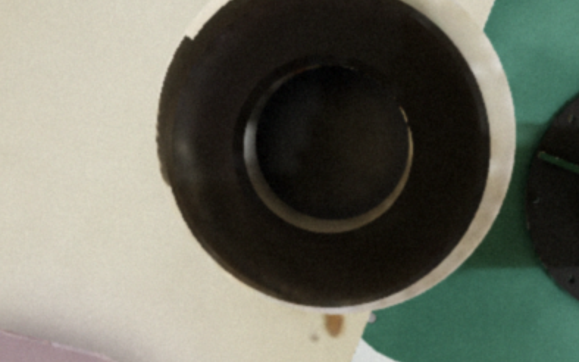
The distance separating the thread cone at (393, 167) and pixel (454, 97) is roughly 0.5 inches.
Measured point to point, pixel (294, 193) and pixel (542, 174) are 27.6 inches apart.
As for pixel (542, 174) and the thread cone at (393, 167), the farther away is pixel (542, 174).
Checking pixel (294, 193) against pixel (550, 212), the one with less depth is pixel (294, 193).
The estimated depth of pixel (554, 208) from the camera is 29.5 inches.
